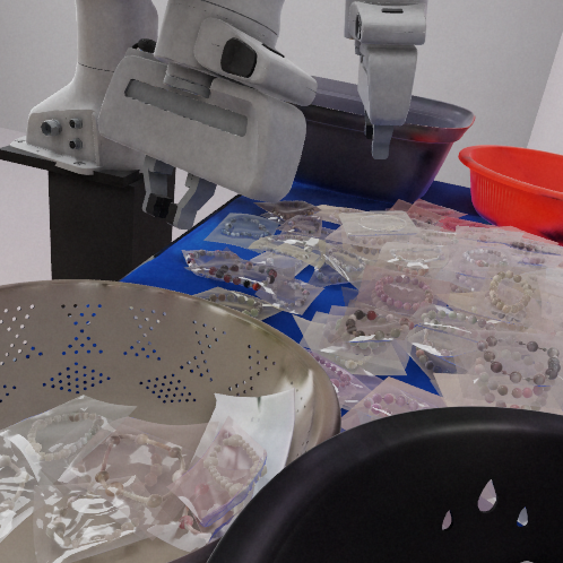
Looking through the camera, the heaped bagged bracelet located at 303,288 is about 63.4 cm away.
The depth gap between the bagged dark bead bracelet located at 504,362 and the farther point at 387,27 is 12.3 cm.
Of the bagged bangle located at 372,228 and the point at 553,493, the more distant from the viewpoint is the bagged bangle located at 372,228.
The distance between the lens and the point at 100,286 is 43.9 cm.
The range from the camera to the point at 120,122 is 52.3 cm.
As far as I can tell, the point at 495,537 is 32.8 cm from the camera.
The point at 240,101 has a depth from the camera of 43.5 cm.
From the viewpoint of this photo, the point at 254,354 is 41.7 cm away.
